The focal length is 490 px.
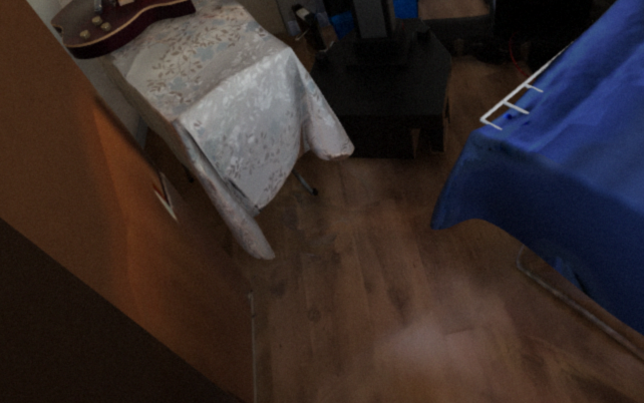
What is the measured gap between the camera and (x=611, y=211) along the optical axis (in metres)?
0.80

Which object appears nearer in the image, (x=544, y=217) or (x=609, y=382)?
(x=544, y=217)

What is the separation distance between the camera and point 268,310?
173.7 centimetres

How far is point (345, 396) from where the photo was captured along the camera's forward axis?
147.6cm

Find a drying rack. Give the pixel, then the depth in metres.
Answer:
(524, 249), 1.569 metres

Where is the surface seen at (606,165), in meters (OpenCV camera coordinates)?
(0.481, -0.060, 0.816)

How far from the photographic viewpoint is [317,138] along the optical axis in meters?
1.40

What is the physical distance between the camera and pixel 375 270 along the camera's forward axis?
5.674 feet

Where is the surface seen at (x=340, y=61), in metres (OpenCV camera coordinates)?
(0.079, -0.591, 2.057)

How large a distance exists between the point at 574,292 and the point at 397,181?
0.75 m

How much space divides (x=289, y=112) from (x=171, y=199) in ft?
1.27

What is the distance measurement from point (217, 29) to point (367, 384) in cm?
110.2

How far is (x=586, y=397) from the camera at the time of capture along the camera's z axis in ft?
4.38

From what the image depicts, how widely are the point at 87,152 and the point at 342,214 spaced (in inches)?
43.47

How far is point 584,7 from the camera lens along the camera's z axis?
1.96m

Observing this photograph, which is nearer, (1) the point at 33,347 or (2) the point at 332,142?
(1) the point at 33,347

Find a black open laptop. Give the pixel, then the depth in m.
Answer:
(557,9), 1.980 m

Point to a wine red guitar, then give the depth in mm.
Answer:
(122, 0), 1340 mm

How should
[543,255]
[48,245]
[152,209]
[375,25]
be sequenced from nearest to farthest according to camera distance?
[48,245], [543,255], [152,209], [375,25]

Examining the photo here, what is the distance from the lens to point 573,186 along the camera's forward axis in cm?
83.8
